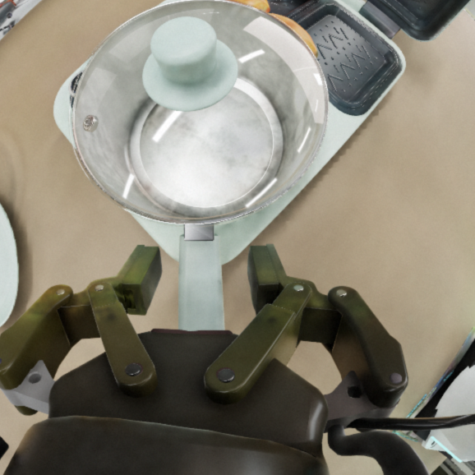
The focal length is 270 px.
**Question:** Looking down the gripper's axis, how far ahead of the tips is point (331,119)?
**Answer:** 3.3 in.

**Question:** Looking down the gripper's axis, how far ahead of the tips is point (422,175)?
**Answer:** 4.8 in.

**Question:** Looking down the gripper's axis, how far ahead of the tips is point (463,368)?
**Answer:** 0.2 in.

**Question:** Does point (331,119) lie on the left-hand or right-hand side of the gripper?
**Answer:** Right.

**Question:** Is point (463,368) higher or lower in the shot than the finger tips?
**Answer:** Lower.

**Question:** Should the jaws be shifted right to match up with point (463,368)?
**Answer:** Yes.

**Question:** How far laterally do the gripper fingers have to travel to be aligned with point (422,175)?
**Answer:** 10.6 in right.

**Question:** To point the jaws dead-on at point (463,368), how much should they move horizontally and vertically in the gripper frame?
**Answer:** 14.8 in right; 8.2 in down.

